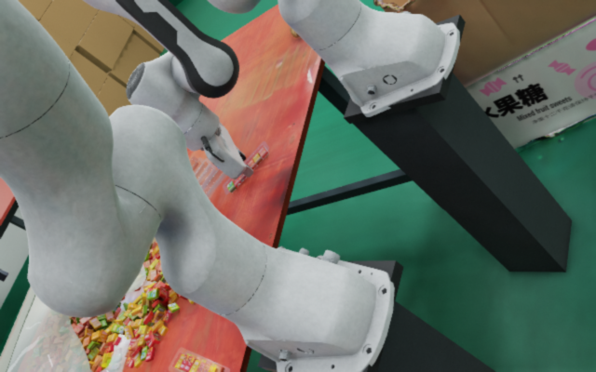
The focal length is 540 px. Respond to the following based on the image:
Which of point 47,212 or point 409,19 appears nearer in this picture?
point 47,212

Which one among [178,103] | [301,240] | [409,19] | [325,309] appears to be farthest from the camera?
[301,240]

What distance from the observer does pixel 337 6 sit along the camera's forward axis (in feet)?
2.785

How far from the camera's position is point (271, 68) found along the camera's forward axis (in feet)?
4.496

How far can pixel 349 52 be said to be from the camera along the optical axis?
0.890m

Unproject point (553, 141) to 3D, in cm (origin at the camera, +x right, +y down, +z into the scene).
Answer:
(71.2, -12.3, 151.5)

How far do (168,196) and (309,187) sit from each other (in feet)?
5.228

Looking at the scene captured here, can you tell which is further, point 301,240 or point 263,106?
point 301,240

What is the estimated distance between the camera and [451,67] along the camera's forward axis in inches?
34.28

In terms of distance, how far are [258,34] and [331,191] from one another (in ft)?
1.763

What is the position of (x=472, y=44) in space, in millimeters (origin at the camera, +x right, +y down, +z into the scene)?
(411, -334, 1280)

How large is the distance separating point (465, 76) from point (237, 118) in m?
0.584

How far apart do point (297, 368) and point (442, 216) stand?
1.015 metres

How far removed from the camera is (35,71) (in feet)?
1.359

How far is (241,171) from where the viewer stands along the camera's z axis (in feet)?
3.435

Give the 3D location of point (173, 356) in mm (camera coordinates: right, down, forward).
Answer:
(-228, 313, 996)

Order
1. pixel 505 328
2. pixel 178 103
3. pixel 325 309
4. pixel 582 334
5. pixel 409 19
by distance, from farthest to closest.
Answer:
1. pixel 505 328
2. pixel 582 334
3. pixel 178 103
4. pixel 409 19
5. pixel 325 309

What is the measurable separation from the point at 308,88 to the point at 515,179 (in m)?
0.485

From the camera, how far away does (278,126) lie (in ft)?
3.883

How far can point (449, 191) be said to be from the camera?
1.138m

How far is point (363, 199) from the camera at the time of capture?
1932mm

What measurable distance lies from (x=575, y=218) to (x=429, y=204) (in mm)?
451

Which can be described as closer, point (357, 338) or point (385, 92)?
point (357, 338)
